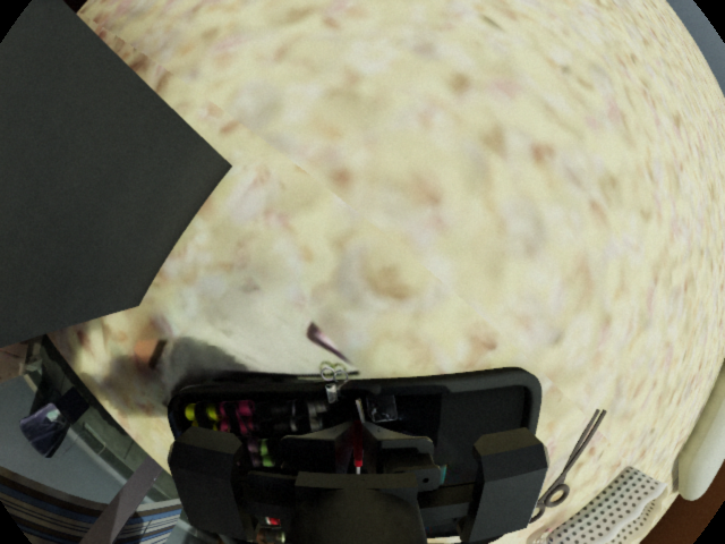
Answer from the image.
Depth of the point at (625, 239) from the viewer? -> Roughly 8.2 in.
Depth reading at the white perforated plastic basket seen at (577, 525)? -> Roughly 8.3 in.
depth from camera for the dark grey scissors seen at (542, 504) -> Roughly 8.3 in.
Estimate how far from the lens the point at (323, 377) is. -> Roughly 7.7 in.
What's the camera's distance to the point at (477, 287)? -> Roughly 8.0 in.
